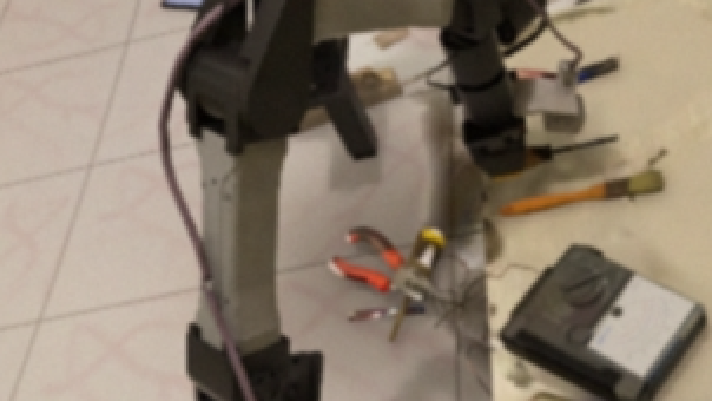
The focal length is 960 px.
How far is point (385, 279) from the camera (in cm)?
126.6
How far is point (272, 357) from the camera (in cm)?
84.4
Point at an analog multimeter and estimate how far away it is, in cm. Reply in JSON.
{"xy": [555, 321], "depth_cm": 93.1}
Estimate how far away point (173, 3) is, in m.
1.869
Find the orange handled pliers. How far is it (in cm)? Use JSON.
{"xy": [404, 281], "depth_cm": 124.8}
